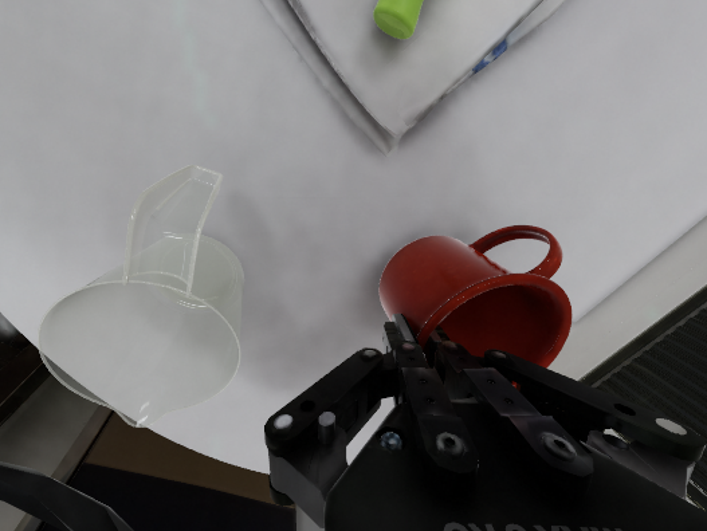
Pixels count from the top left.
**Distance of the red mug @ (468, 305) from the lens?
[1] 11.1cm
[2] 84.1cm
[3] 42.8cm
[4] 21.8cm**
4

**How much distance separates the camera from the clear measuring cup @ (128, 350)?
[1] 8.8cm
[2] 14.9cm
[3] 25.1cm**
2

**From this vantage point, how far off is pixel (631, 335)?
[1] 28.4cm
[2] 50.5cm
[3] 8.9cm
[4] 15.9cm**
1

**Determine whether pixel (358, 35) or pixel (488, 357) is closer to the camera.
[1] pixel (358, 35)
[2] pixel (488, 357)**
2

